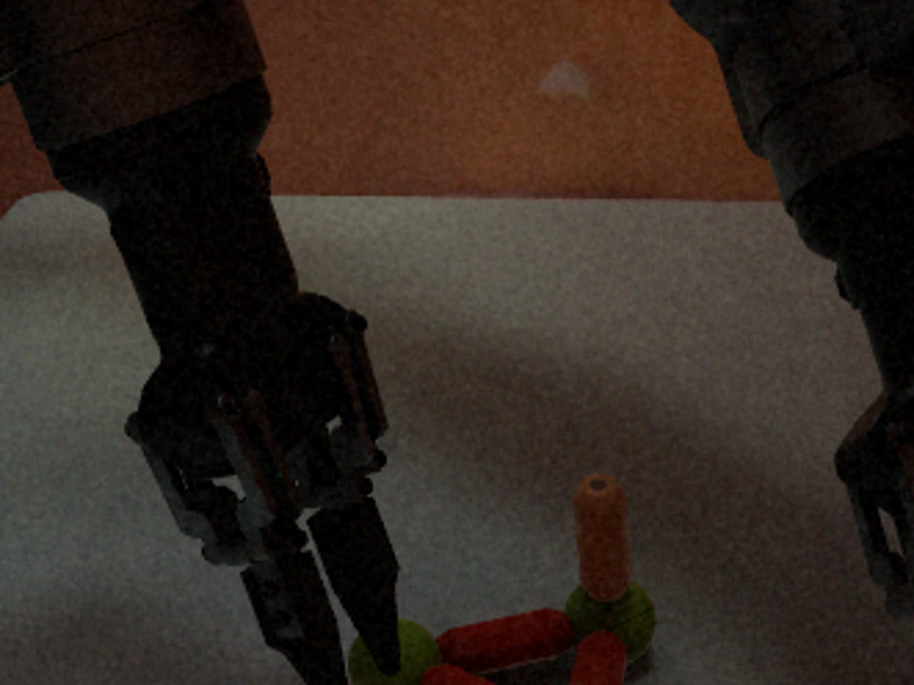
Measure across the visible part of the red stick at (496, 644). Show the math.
Physical size: about 4.9 cm
Endpoints: (442, 656), (571, 628)
Apparent size = sqrt((571 - 442)^2 + (656 - 628)^2) = 132 px
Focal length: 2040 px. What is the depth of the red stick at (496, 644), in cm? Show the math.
Depth = focal length * physical size / apparent size = 2040 * 4.9 / 132 = 75.7 cm
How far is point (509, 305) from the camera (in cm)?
107.0
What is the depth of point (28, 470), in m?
0.922
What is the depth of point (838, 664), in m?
0.756
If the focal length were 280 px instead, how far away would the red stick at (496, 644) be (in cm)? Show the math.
Depth = focal length * physical size / apparent size = 280 * 4.9 / 132 = 10.4 cm
